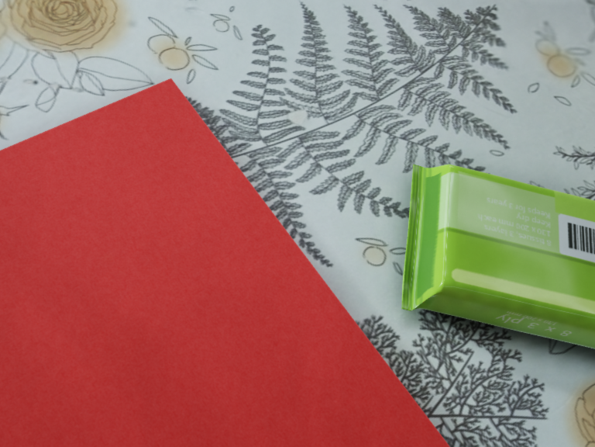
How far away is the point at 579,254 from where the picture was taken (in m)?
0.248

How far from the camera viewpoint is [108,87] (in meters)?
0.262

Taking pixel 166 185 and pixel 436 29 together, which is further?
pixel 436 29

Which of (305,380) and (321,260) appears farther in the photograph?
(321,260)

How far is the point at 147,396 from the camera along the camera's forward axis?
211 mm

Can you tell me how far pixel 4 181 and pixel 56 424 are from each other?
77mm

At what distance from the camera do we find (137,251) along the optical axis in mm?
231

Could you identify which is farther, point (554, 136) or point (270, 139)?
point (554, 136)

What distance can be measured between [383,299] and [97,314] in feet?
0.292

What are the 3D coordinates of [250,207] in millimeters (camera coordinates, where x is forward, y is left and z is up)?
(247, 15, 5)

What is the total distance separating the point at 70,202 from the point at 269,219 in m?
0.062

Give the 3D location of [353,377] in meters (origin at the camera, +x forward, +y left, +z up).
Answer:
(0.227, -0.017, -0.045)

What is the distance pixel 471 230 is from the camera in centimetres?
24.3

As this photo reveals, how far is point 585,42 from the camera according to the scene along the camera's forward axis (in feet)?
1.066

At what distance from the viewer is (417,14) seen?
31.2 cm

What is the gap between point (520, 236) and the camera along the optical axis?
24.6 centimetres

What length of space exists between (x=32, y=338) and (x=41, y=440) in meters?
0.028
